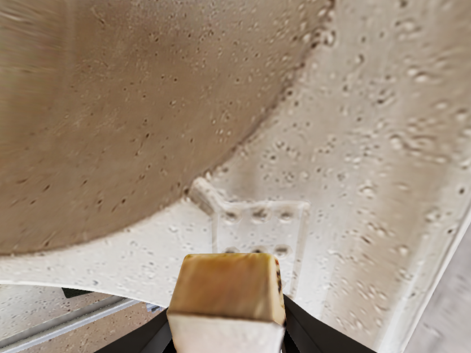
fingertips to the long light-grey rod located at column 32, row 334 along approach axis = 0.20 m
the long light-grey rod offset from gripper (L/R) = Left by 0.29 m
